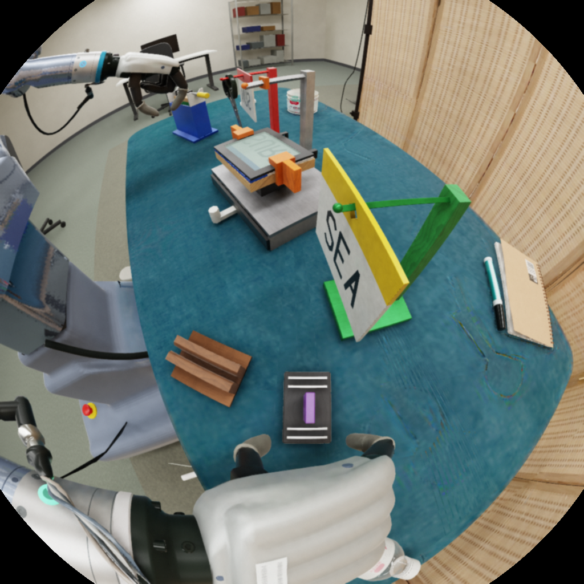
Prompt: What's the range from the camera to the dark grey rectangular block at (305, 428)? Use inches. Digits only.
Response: 9.2

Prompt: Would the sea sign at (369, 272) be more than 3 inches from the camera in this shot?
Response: yes

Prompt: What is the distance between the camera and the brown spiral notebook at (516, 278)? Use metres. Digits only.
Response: 0.332

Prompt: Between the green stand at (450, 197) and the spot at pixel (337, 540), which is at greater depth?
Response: green stand at (450, 197)

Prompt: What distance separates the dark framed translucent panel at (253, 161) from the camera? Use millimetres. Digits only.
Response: 313

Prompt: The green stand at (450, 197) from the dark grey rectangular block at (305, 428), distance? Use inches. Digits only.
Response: 10.4

